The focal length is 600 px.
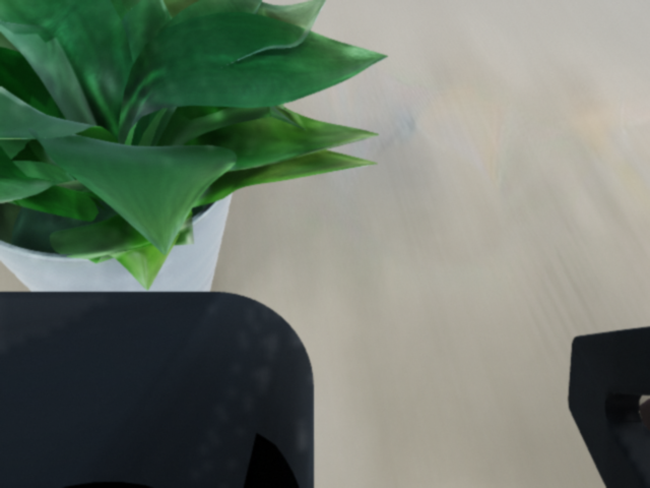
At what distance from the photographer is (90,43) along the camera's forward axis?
0.740 ft

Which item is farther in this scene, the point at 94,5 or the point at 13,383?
the point at 94,5

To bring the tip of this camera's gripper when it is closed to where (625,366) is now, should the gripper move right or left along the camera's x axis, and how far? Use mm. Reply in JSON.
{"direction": "right", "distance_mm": 48}

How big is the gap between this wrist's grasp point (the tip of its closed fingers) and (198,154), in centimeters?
10.6

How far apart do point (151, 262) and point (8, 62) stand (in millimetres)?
90

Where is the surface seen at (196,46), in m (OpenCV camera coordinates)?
(-0.046, -0.070, 0.214)

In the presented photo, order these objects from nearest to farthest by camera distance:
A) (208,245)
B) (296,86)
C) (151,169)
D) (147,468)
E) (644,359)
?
(147,468) → (644,359) → (151,169) → (296,86) → (208,245)

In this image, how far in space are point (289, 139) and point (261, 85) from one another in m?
0.03

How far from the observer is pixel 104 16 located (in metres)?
0.23

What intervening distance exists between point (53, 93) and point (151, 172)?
56 millimetres

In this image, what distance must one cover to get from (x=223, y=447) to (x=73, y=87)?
23.1 centimetres

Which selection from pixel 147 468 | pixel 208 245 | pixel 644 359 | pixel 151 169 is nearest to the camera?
pixel 147 468

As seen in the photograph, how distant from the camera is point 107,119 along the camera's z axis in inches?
9.37

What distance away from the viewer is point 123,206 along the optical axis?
0.16 m

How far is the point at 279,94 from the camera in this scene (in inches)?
7.89

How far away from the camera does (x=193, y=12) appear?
0.24m

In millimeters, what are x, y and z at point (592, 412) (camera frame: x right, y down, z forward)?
(47, 29, 105)

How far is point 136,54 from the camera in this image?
0.771ft

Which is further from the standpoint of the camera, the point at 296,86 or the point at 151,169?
the point at 296,86

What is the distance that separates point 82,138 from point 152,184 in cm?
3.3

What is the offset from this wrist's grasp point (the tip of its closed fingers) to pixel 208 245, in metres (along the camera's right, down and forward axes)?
(-0.047, -0.024, 0.132)

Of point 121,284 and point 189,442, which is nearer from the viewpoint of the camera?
point 189,442

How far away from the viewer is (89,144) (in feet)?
0.59

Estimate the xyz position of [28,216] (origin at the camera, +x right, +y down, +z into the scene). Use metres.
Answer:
(-0.127, -0.012, 0.257)

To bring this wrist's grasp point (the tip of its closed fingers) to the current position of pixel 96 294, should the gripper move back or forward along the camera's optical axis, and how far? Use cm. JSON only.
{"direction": "back", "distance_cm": 7.9}

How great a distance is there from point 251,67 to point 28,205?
0.287ft

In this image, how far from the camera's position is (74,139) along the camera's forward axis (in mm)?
181
